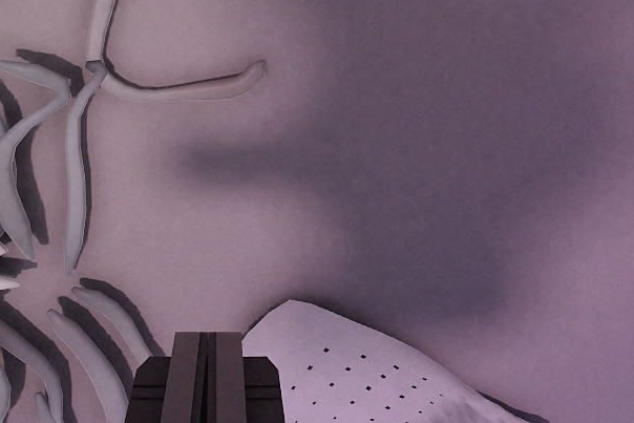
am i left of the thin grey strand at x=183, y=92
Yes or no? No.
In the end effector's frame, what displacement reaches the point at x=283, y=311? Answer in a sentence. You'd move 2.5 centimetres right, 5.9 centimetres down and 14.7 centimetres forward.
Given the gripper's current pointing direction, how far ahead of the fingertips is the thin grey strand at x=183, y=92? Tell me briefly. About 11.4 centimetres along the axis.
